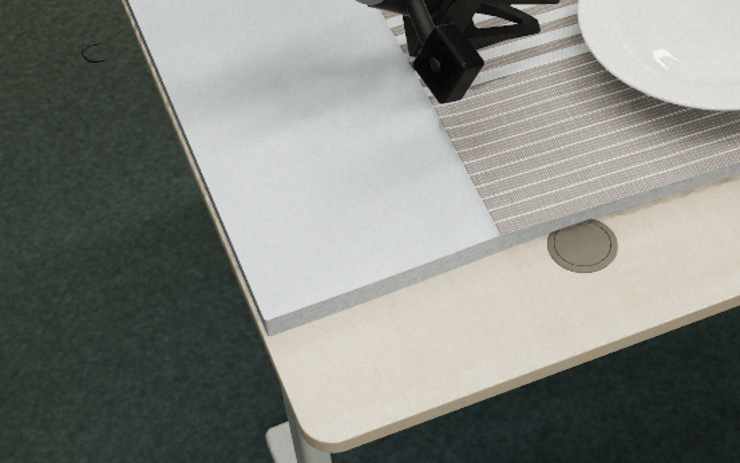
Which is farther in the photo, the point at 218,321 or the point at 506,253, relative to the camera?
the point at 218,321

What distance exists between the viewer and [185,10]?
114.0 cm

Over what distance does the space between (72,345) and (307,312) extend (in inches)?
33.43

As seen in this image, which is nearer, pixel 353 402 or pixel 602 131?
pixel 353 402

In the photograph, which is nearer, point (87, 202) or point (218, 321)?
point (218, 321)

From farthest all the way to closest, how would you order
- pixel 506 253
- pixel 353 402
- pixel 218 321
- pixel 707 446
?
pixel 218 321, pixel 707 446, pixel 506 253, pixel 353 402

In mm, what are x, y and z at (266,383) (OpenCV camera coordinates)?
(-133, 196, 1662)

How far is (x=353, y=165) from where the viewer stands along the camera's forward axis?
1.021 metres

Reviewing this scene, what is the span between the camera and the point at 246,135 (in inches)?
41.16

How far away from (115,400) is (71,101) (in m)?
0.556

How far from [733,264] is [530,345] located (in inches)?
6.61

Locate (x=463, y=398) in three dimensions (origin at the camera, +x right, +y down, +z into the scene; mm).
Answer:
(66, 118, 914)

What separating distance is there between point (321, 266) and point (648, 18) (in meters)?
0.357

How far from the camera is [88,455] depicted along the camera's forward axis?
1.610m

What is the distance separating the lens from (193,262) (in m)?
1.788

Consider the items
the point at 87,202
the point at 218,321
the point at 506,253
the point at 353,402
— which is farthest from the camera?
the point at 87,202

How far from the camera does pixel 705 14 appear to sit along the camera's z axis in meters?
1.084

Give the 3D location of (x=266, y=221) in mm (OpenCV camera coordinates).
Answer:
(-79, -8, 990)

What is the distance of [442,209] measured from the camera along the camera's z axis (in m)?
0.989

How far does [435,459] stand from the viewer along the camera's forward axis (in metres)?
1.582

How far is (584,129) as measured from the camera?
1029mm

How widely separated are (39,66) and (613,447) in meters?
1.081

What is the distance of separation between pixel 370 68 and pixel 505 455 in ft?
2.176
